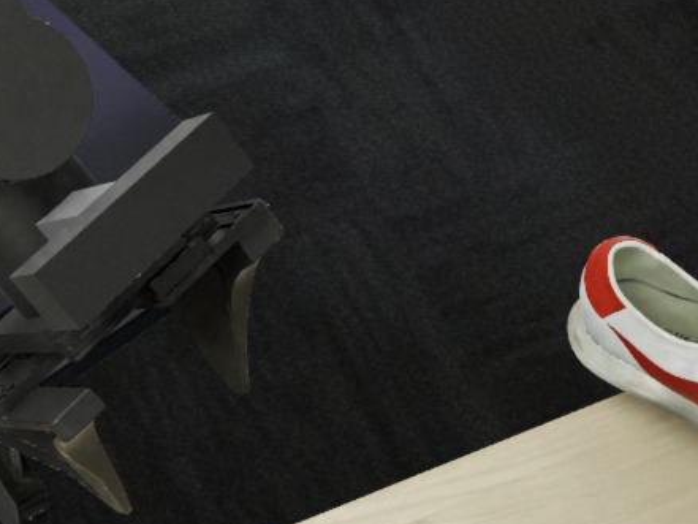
A string stretched from pixel (x=466, y=276) to pixel (x=692, y=60) would measure 19.4 inches.
Seen from the camera, pixel (x=603, y=420) lies at a depth of 34.0 inches.
Pixel (x=132, y=233) appears at a camera distance of 22.8 inches.
Checking pixel (x=81, y=423) against pixel (x=466, y=276), the one with less depth is pixel (x=81, y=423).
Pixel (x=629, y=140) lies at roughly 84.2 inches from the camera.
The camera is separated from pixel (x=692, y=60) by 87.7 inches.
